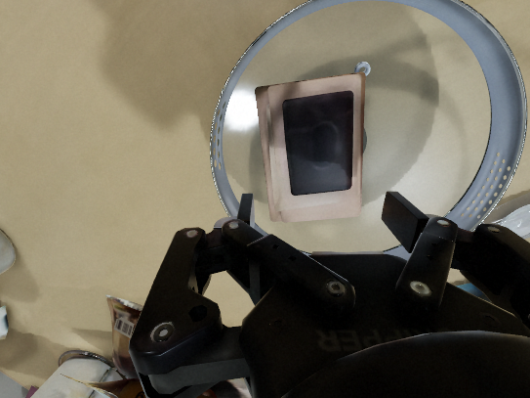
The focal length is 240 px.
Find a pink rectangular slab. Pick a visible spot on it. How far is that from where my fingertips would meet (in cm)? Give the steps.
Where the fingertips would meet: pixel (315, 196), depth ≈ 17.1 cm
Pink rectangular slab: pixel (322, 178), depth ≈ 19.0 cm
Ahead = object depth - fingertip depth = 19.0 - 17.1 = 1.9 cm
Right of the fingertips ≈ 1.0 cm
Down from the fingertips ≈ -1.4 cm
Distance = √(ahead² + right² + down²) = √(1.9² + 1.0² + (-1.4)²) = 2.6 cm
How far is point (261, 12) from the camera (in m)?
0.201
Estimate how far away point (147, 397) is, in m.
0.067
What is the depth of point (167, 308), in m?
0.071
